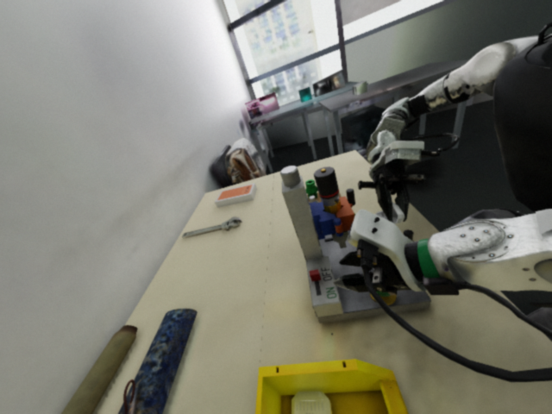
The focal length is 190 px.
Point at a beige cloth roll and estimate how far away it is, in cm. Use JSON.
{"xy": [108, 370], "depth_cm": 38.9}
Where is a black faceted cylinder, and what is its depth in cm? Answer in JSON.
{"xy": [324, 173], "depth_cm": 31.6}
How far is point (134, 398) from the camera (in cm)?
32.2
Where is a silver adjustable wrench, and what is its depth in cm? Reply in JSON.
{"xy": [231, 225], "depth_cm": 70.3}
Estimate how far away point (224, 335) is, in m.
0.402
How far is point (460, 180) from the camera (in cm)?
158.4
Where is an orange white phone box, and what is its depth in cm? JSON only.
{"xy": [227, 196], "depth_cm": 87.8}
